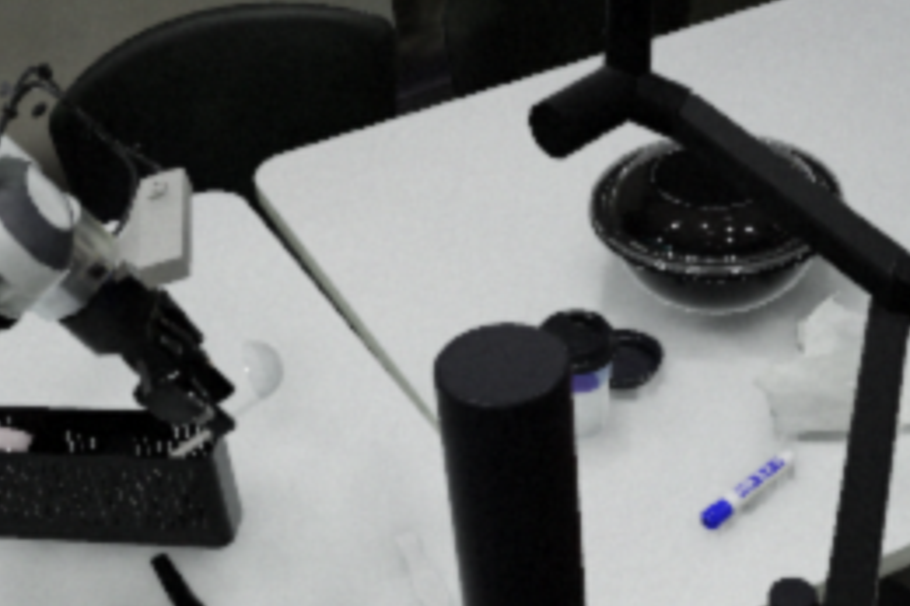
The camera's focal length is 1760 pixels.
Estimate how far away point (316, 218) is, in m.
1.984
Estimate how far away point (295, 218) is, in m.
1.987
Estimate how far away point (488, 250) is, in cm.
191.2
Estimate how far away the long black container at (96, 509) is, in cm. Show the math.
True size ≈ 12.5 cm
Edges: (84, 542), (90, 406)
Size in the image = √((90 − 84)² + (542 − 406)²) = 136 px
Distance from the camera = focal length × true size / size in the image = 1760 × 12.5 / 136 = 161.8 cm
